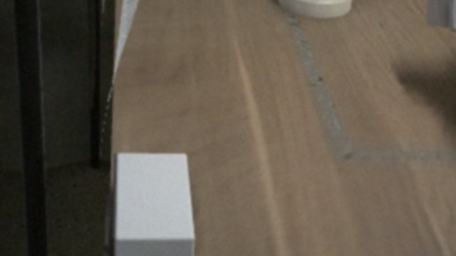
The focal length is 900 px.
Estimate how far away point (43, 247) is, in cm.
97.2
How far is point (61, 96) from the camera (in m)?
2.34
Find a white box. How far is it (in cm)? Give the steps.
Position in the image: (144, 213)
Endpoints: (112, 213), (192, 213)
Span in pixels = 192 - 112 = 80 px
Actual span: about 7.4 cm
Distance = focal length * actual span / span in pixels = 900 * 7.4 / 80 = 83.2 cm
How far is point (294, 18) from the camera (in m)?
1.36
